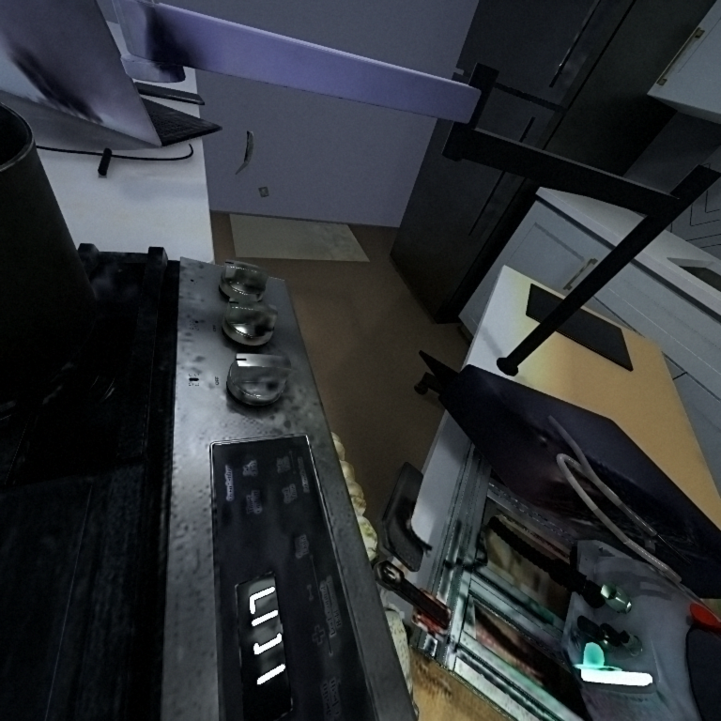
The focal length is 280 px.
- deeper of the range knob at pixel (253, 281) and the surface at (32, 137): The range knob at pixel (253, 281).
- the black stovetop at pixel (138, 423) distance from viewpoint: 195 millimetres.
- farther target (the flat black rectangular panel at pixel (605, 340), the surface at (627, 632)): The flat black rectangular panel at pixel (605, 340).
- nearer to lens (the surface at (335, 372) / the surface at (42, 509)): The surface at (42, 509).
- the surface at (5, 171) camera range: 130 millimetres.
